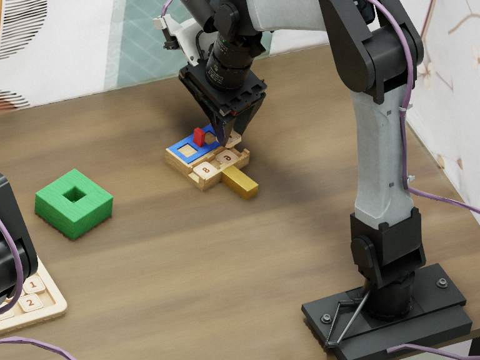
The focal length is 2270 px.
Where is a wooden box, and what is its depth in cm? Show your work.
Pixel: (178, 157)
Edge pixels: (181, 140), (257, 193)
Apparent size = √((257 - 181)² + (193 - 140)²) = 93 px
Real size ≈ 13.5 cm
Depth = focal length · real size / apparent size = 2270 · 13.5 / 93 = 329.5 cm
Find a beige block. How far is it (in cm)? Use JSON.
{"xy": [27, 306], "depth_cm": 293.6}
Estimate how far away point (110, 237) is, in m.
3.059
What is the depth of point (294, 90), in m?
3.312
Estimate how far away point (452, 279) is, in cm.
305.5
